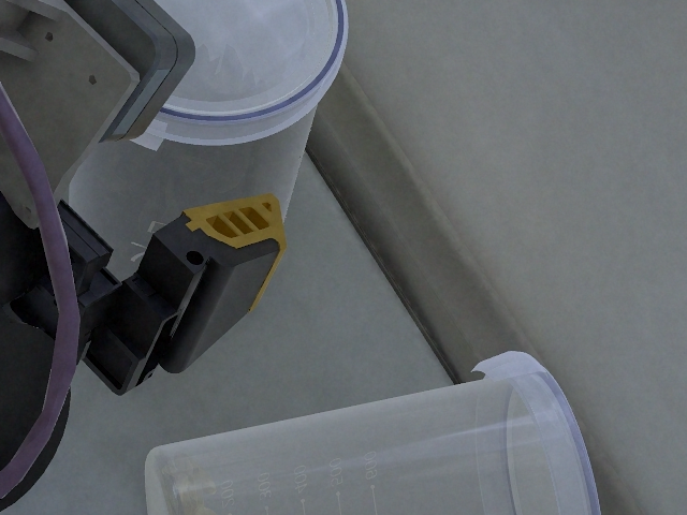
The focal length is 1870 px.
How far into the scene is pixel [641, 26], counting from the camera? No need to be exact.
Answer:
about 59 cm
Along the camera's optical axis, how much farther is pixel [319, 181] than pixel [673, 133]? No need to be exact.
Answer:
about 19 cm
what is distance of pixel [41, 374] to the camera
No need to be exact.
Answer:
about 52 cm
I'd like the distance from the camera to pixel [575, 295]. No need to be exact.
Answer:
about 69 cm
